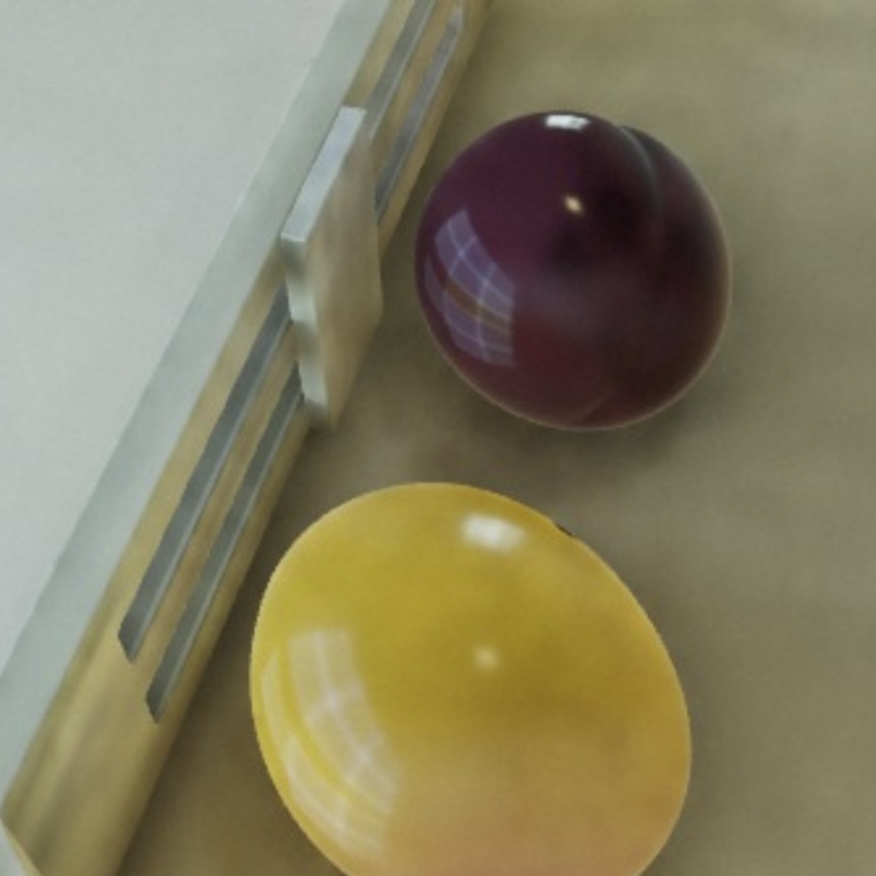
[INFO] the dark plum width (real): 5.3 centimetres.
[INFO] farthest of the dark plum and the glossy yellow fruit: The dark plum.
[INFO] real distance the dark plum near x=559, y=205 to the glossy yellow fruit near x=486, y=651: 8.2 centimetres.
